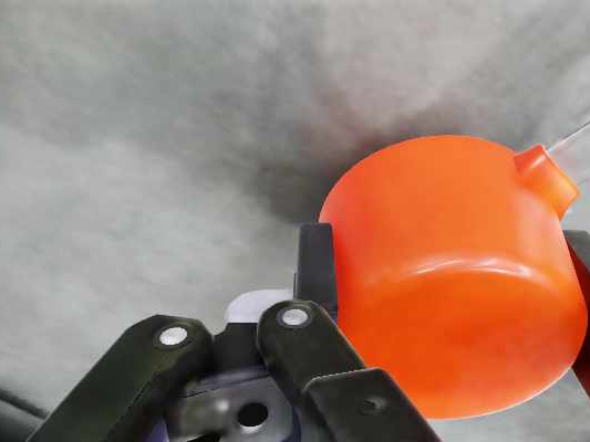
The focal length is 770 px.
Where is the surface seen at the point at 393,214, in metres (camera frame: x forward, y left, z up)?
(0.143, -0.018, 0.001)

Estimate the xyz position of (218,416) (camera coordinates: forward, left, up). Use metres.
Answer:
(0.117, 0.012, -0.030)

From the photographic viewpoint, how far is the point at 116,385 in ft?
0.34

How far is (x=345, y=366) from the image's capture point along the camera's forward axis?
4.26 inches

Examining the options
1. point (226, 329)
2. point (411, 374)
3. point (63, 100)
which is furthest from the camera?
point (63, 100)

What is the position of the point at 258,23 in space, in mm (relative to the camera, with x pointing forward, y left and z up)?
(161, 8, 41)

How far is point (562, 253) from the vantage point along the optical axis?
143mm

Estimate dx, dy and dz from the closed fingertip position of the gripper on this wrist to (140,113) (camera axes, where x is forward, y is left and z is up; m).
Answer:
(0.007, 0.067, 0.033)

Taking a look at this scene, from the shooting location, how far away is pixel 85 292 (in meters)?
0.22

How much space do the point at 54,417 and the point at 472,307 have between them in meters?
0.07

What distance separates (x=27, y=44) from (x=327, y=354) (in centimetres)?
9.8

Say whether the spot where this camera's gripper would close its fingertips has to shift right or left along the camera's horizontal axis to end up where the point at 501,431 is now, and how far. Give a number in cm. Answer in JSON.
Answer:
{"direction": "right", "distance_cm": 4.4}

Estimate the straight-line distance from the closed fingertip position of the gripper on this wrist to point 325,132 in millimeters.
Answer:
40

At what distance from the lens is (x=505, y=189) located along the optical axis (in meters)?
0.15

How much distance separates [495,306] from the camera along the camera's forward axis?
13.8cm

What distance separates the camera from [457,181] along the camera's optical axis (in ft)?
0.47

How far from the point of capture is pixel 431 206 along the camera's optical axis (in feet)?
0.46

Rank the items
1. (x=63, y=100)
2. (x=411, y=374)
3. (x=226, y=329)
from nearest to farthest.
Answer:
(x=226, y=329) → (x=411, y=374) → (x=63, y=100)

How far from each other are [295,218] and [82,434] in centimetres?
11.2

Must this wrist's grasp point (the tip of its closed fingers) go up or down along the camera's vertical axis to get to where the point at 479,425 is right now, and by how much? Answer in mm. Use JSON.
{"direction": "down", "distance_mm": 66}

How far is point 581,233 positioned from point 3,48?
0.418 ft

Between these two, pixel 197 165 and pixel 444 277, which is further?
pixel 197 165

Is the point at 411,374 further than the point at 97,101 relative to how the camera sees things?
No

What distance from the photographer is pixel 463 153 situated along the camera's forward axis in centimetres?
15.1

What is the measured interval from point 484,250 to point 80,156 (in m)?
0.10

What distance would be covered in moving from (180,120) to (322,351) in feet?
0.28

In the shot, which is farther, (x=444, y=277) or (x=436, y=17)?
(x=436, y=17)
